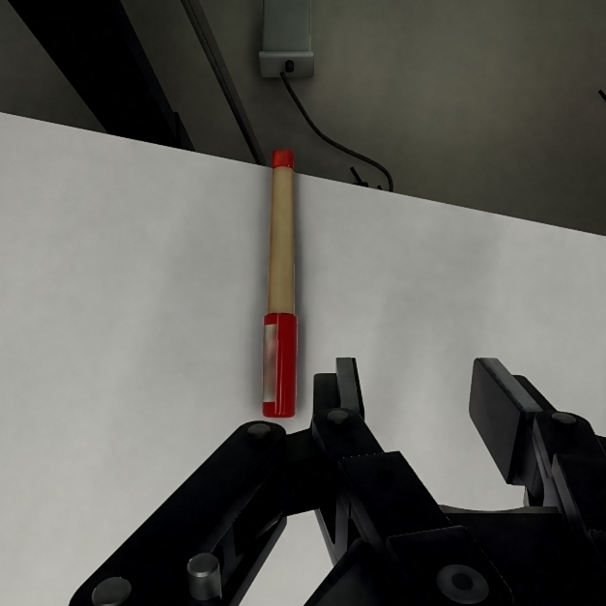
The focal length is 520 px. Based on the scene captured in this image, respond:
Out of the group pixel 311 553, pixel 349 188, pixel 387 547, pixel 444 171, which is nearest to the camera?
pixel 387 547

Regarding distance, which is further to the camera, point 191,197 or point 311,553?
point 191,197

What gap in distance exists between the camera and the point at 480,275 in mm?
254

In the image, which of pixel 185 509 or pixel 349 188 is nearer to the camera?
pixel 185 509

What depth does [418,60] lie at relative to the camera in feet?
3.594

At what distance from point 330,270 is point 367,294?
22mm

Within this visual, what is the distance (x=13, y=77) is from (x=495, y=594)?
1331mm

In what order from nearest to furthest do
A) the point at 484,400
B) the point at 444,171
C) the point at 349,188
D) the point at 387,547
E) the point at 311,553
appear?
the point at 387,547, the point at 484,400, the point at 311,553, the point at 349,188, the point at 444,171

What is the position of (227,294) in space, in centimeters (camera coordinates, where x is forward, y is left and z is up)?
(25.4, 3.7, 0.4)

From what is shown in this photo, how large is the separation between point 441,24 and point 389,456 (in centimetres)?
122.5

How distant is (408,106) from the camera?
3.529 ft

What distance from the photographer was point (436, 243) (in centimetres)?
25.7

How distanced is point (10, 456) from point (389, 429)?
0.178 metres

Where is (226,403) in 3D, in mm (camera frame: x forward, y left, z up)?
(244, 36, -48)

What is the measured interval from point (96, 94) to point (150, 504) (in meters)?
0.443

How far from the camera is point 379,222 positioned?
0.853ft

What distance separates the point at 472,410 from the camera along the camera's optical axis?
0.538ft

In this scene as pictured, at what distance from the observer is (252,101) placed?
1085 mm

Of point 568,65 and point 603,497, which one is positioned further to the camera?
point 568,65

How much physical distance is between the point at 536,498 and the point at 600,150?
1136mm

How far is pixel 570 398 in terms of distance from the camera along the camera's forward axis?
242mm

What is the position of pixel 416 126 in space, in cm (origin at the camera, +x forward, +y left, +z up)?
(106.7, -23.5, 36.7)

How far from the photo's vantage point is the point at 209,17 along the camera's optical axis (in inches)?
44.26
